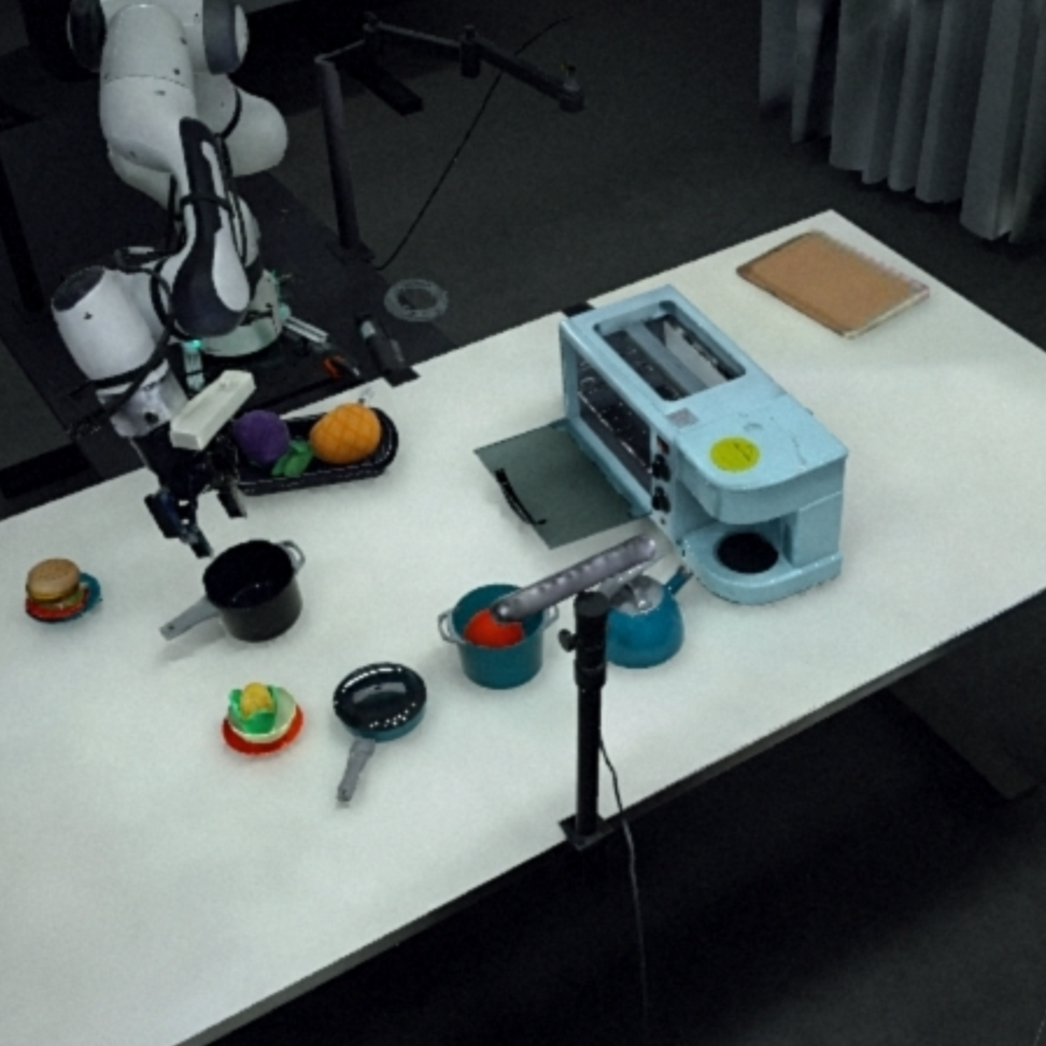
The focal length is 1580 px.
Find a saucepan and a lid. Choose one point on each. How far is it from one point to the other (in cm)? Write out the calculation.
Saucepan: pixel (259, 592), depth ≈ 208.3 cm
Lid: pixel (364, 702), depth ≈ 190.3 cm
Offset across the image ≈ 20.8 cm
Depth offset = 208.3 − 190.3 = 18.0 cm
Distance = √(offset across the image² + depth offset²) = √(20.8² + 18.0²) = 27.5 cm
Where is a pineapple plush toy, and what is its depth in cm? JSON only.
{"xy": [338, 434], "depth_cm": 223.8}
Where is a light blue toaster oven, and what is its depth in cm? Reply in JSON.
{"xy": [762, 497], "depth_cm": 193.6}
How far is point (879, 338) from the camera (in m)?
2.49
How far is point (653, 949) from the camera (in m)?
2.57
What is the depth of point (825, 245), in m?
2.67
